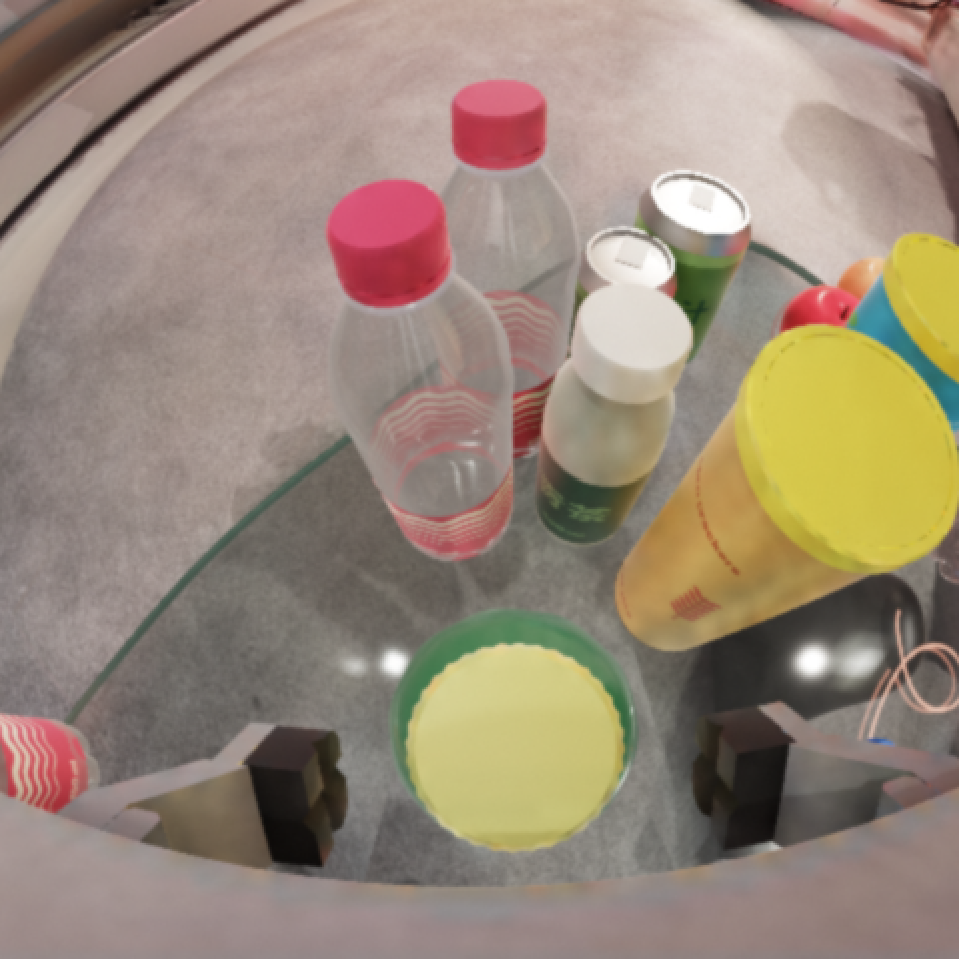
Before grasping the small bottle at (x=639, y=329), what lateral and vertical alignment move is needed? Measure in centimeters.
right 4 centimeters / up 10 centimeters
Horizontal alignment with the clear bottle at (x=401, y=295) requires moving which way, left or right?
left
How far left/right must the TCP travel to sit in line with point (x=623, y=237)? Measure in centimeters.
right 6 centimeters
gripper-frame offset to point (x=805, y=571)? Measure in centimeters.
right 8 centimeters / up 2 centimeters / forward 5 centimeters
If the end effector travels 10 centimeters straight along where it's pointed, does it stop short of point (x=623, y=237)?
yes
